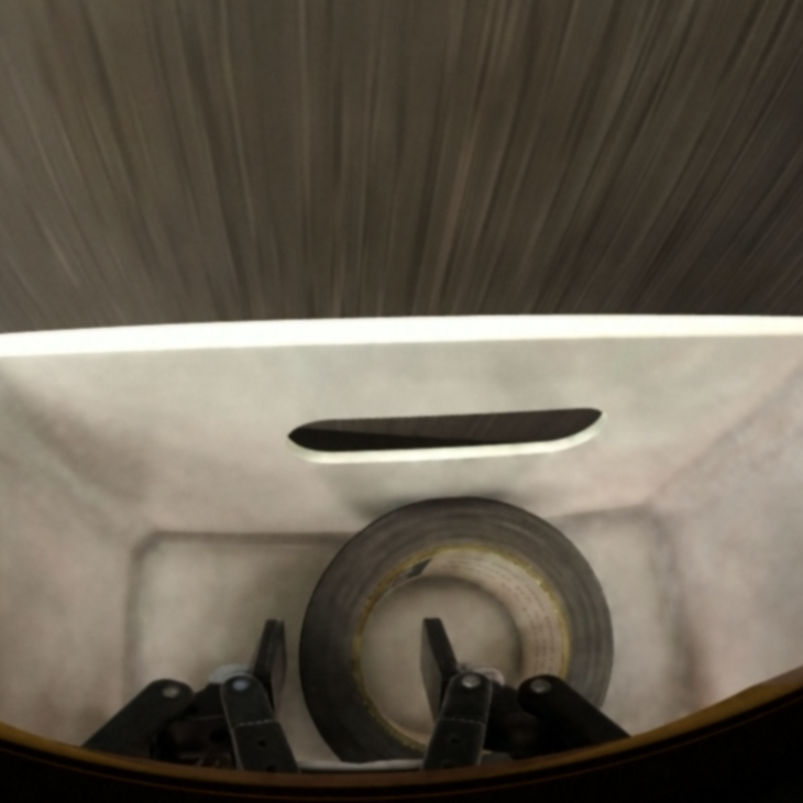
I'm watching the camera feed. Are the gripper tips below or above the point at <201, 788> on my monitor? above
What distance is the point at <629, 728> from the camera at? 0.189 meters
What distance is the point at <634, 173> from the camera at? 0.325 meters
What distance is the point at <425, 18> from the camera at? 0.256 meters
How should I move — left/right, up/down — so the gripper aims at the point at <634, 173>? right 0.193 meters and up 0.215 meters
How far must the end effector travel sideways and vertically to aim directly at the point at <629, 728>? right 0.130 meters and down 0.076 meters
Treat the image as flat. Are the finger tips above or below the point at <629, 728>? above
